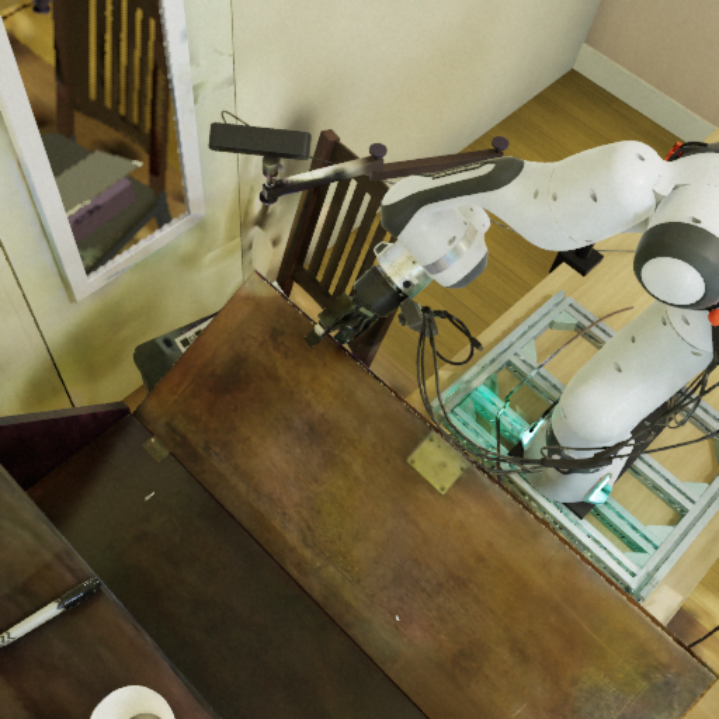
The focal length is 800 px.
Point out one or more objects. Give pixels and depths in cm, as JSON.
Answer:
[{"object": "chair", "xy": [289, 259], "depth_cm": 189.2}]

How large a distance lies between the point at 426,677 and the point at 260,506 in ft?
1.24

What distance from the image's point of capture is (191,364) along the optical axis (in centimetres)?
140.6

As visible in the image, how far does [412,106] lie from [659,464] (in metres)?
1.43

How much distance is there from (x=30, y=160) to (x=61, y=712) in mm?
956

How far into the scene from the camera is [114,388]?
2.23m

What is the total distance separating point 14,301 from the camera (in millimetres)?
1689

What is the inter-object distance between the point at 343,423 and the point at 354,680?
1.307ft

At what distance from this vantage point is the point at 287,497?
131.9 cm

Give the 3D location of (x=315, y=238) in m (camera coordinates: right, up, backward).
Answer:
(-0.142, 0.389, -2.549)

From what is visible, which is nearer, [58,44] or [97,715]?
[97,715]

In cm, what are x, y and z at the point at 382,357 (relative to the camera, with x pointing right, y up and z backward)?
(7.2, 0.7, -247.6)

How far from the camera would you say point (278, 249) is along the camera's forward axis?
2415 mm

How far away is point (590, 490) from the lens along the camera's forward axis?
1397mm

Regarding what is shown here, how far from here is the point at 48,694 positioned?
0.94 meters

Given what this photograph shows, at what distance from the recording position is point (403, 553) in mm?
1256

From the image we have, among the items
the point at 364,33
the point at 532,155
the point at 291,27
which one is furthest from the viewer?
the point at 532,155

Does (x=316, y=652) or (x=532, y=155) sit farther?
(x=532, y=155)
